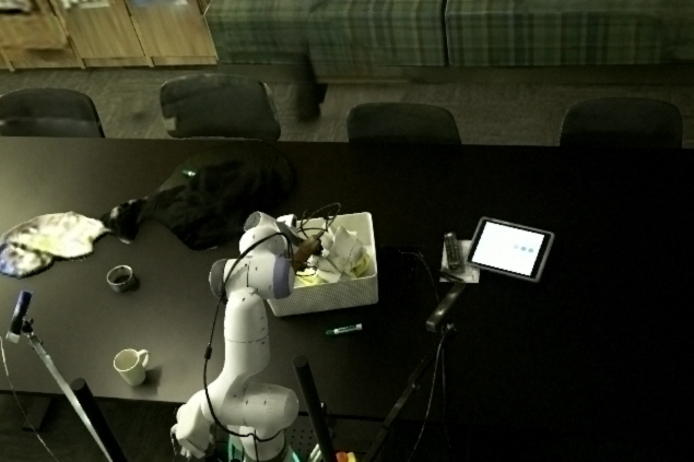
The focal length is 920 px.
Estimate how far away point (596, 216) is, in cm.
327.8
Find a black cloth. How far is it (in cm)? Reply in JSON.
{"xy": [203, 187], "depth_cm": 354.8}
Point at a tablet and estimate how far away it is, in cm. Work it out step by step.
Position in the image: (493, 253)
Opposite edges: (472, 239), (547, 258)
Apparent size = sqrt((547 - 472)^2 + (258 - 239)^2) = 77 px
True size: about 26.7 cm
Distance = focal length * true size / apparent size = 920 * 26.7 / 77 = 319.0 cm
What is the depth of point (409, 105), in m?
3.605
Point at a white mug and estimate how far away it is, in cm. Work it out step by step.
Position in the image: (130, 367)
Opposite edges: (131, 349), (131, 385)
Apparent size = 385 - 349 = 36 px
True size: about 11.6 cm
Distance = focal length * true size / apparent size = 920 * 11.6 / 36 = 296.4 cm
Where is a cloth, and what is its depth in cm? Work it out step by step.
Position in the image: (51, 232)
Opposite edges: (1, 237), (102, 237)
Apparent size = 102 - 1 = 101 px
True size: about 37.7 cm
Distance = focal length * true size / apparent size = 920 * 37.7 / 101 = 343.4 cm
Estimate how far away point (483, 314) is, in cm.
304.4
